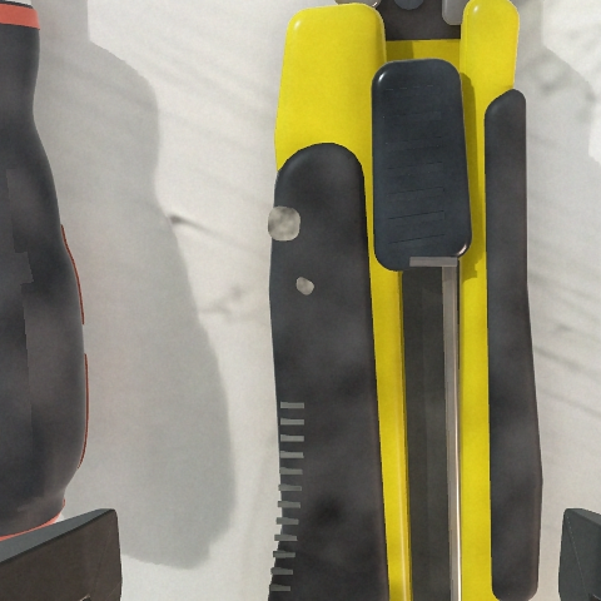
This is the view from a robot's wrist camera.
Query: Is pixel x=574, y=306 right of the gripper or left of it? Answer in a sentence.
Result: Compared with the jaws, pixel x=574, y=306 is off to the right.
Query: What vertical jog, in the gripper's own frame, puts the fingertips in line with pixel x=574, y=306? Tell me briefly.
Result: It's 31 mm up in the gripper's frame.
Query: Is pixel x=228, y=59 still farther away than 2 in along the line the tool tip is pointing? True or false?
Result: False.
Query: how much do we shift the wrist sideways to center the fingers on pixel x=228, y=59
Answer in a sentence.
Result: The lateral offset of pixel x=228, y=59 from the gripper fingertips is 18 mm left.
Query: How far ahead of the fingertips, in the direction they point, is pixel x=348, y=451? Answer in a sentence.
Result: The forward offset of pixel x=348, y=451 from the gripper's fingertips along the tool axis is 12 mm.
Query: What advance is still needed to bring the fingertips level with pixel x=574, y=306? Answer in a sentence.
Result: The gripper's remaining advance to be level with pixel x=574, y=306 is 27 mm.
